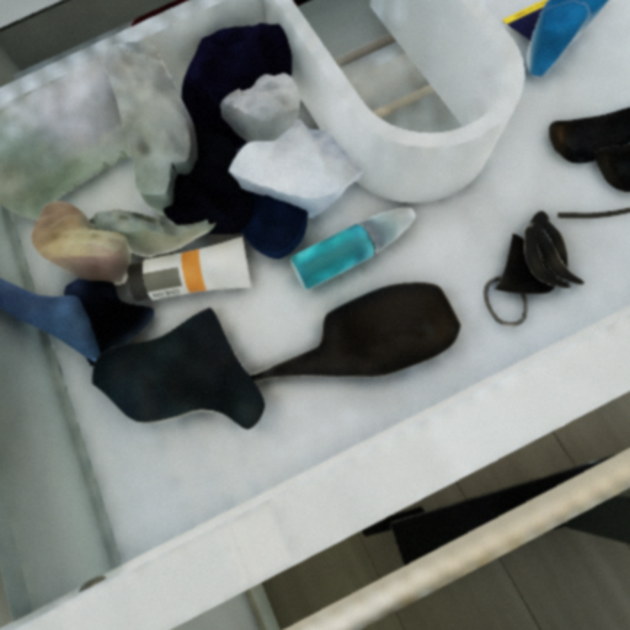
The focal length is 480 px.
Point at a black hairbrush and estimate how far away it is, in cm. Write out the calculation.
Pixel: (412, 322)
Edge pixels: (338, 305), (365, 376)
Size in the image = √((365 − 338)² + (376 − 305)²) = 76 px
Real size ≈ 5.0 cm
Distance = focal length × real size / size in the image = 480 × 5.0 / 76 = 31.6 cm
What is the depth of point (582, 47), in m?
0.388
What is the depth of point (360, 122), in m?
0.309
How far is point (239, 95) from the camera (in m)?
0.351
